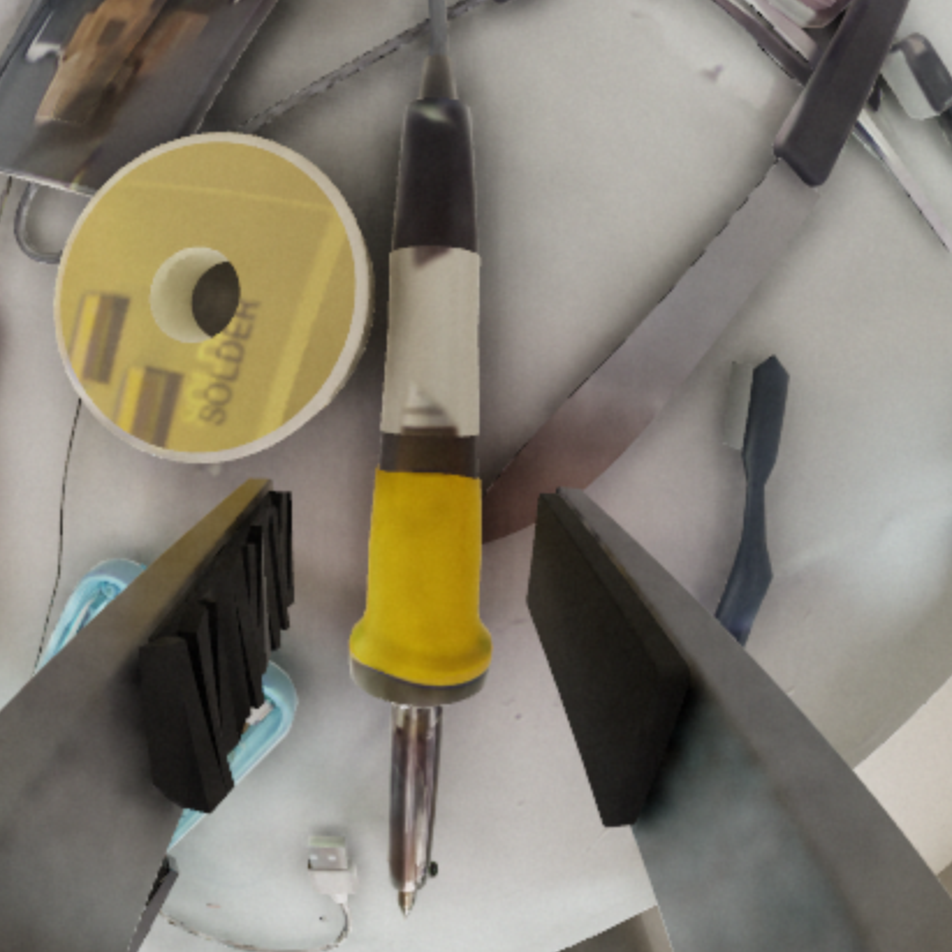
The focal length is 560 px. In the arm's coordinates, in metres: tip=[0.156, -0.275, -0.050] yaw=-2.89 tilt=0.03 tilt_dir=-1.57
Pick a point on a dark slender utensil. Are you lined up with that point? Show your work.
Dark slender utensil: pixel (767, 387)
Spot straight below the gripper: (412, 513)
Error right in the image ≈ 0.078 m
Error up in the image ≈ 0.029 m
Image right, in the arm's axes = (cos(yaw), sin(yaw)) = (cos(-2.89), sin(-2.89)) = (-0.969, -0.249)
Image up, in the arm's axes = (-sin(yaw), cos(yaw)) = (0.249, -0.969)
Move = error right × image right + error up × image up = 0.078 × (-0.969, -0.249) + 0.029 × (0.249, -0.969) = (-0.068, -0.048) m
Goal = tip + move = (0.156, -0.275) + (-0.068, -0.048) = (0.088, -0.323) m
Distance to move = √((-0.068)² + (-0.048)²) = 0.083 m
Lined up (within 0.02 m)? 0.083 ≥ 0.02, so no
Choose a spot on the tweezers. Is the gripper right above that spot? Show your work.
Tweezers: pixel (756, 1)
Spot straight below the gripper: (412, 513)
Error right in the image ≈ 0.082 m
Error up in the image ≈ 0.132 m
Image right, in the arm's axes = (cos(yaw), sin(yaw)) = (cos(-2.89), sin(-2.89)) = (-0.969, -0.249)
Image up, in the arm's axes = (-sin(yaw), cos(yaw)) = (0.249, -0.969)
Move = error right × image right + error up × image up = 0.082 × (-0.969, -0.249) + 0.132 × (0.249, -0.969) = (-0.047, -0.148) m
Goal = tip + move = (0.156, -0.275) + (-0.047, -0.148) = (0.109, -0.423) m
Distance to move = √((-0.047)² + (-0.148)²) = 0.155 m
Lined up (within 0.02 m)? 0.155 ≥ 0.02, so no
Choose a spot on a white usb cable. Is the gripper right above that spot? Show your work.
White usb cable: pixel (330, 874)
Spot straight below the gripper: (412, 513)
Error right in the image ≈ -0.022 m
Error up in the image ≈ -0.130 m
Image right, in the arm's axes = (cos(yaw), sin(yaw)) = (cos(-2.89), sin(-2.89)) = (-0.969, -0.249)
Image up, in the arm's axes = (-sin(yaw), cos(yaw)) = (0.249, -0.969)
Move = error right × image right + error up × image up = -0.022 × (-0.969, -0.249) + (-0.130) × (0.249, -0.969) = (-0.011, 0.131) m
Goal = tip + move = (0.156, -0.275) + (-0.011, 0.131) = (0.145, -0.144) m
Distance to move = √((-0.011)² + 0.131²) = 0.131 m
Lined up (within 0.02 m)? 0.131 ≥ 0.02, so no
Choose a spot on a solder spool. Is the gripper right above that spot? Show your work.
Solder spool: pixel (242, 406)
Spot straight below the gripper: (412, 513)
Error right in the image ≈ -0.031 m
Error up in the image ≈ 0.019 m
Image right, in the arm's axes = (cos(yaw), sin(yaw)) = (cos(-2.89), sin(-2.89)) = (-0.969, -0.249)
Image up, in the arm's axes = (-sin(yaw), cos(yaw)) = (0.249, -0.969)
Move = error right × image right + error up × image up = -0.031 × (-0.969, -0.249) + 0.019 × (0.249, -0.969) = (0.035, -0.011) m
Goal = tip + move = (0.156, -0.275) + (0.035, -0.011) = (0.191, -0.286) m
Distance to move = √(0.035² + (-0.011)²) = 0.037 m
Lined up (within 0.02 m)? 0.037 ≥ 0.02, so no
